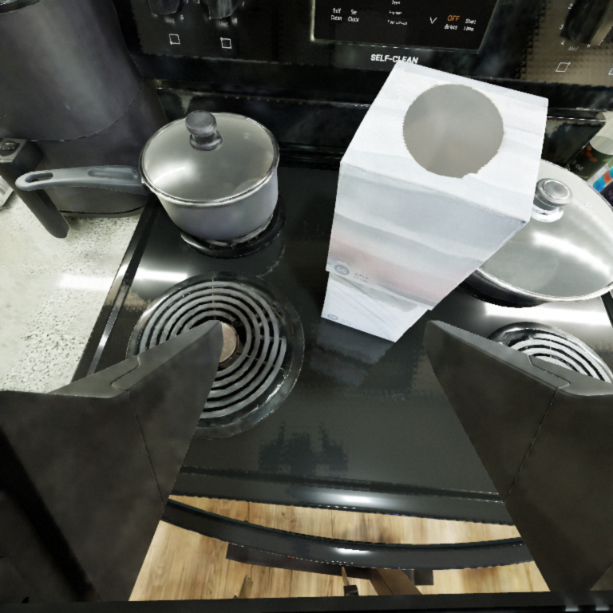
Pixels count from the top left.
| viewer distance to the tissue box located at 414,245 | 21 cm |
| the point at 532,137 or the oven door handle located at 314,551 farther away | the oven door handle located at 314,551 |
| camera range to the grey saucepan located at 192,223 | 41 cm |
| depth of the point at 519,175 | 17 cm |
| the point at 130,350 distance from lens | 38 cm |
| the point at 518,363 range from camera | 7 cm |
| sensor-to-point at 433,493 distance | 32 cm |
| the point at 433,66 depth beyond the point at 405,567 | 6 cm |
